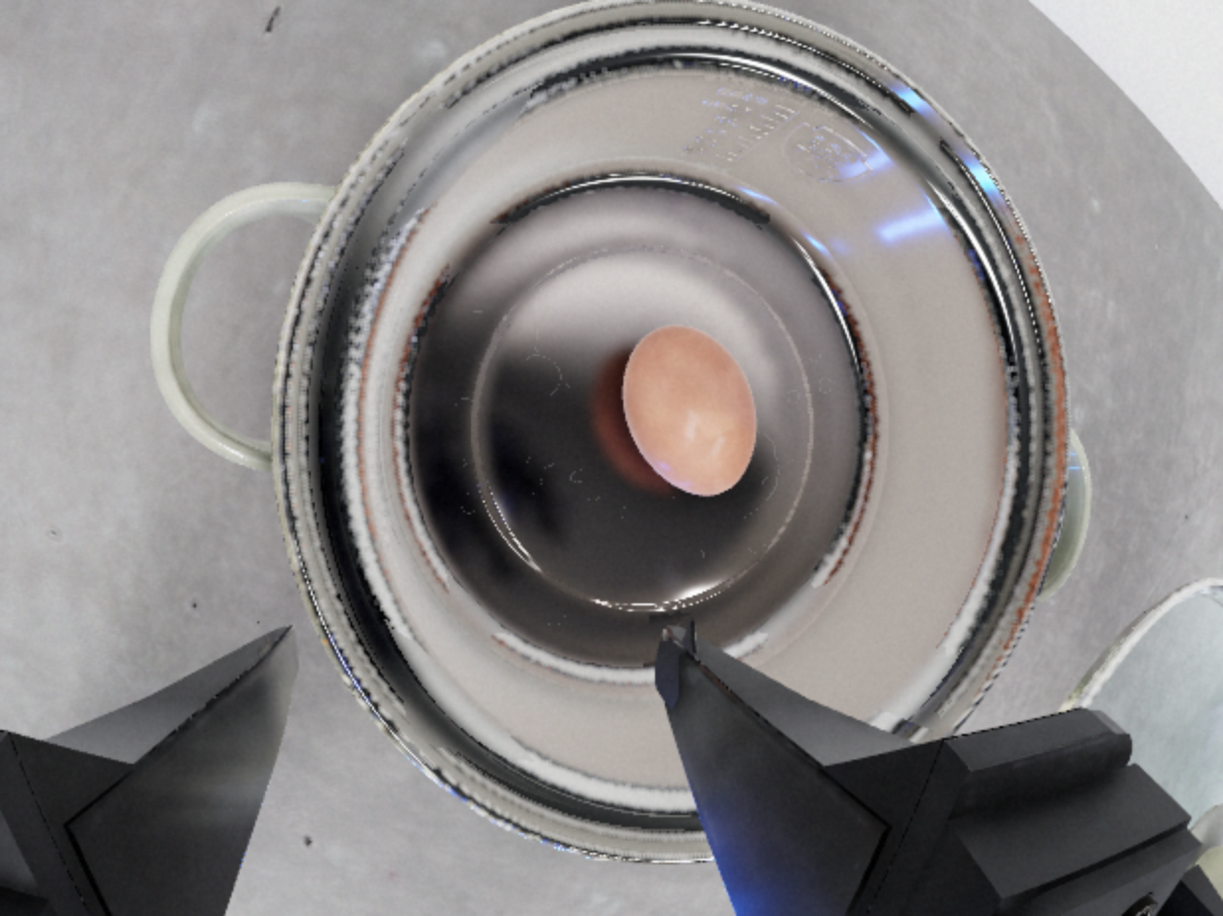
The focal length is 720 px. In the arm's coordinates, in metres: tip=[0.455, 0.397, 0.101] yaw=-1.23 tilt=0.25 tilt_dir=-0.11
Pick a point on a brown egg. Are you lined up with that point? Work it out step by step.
Brown egg: at (677, 382)
Where the gripper would land: (442, 550)
Offset right in the picture ≈ 0.067 m
Offset up in the picture ≈ 0.057 m
Picture right, in the arm's axes = (cos(yaw), sin(yaw)) = (cos(-1.23), sin(-1.23)) = (0.334, -0.942)
Picture up, in the arm's axes = (-sin(yaw), cos(yaw)) = (0.942, 0.334)
Move = offset right · picture right + offset up · picture up = 0.067 · (0.334, -0.942) + 0.057 · (0.942, 0.334) = (0.076, -0.044) m
Goal = tip + move = (0.455, 0.397) + (0.076, -0.044) = (0.531, 0.353) m
Length of the move = √(0.076² + (-0.044)²) = 0.088 m
Lined up (within 0.02 m)? 0.088 ≥ 0.02, so no
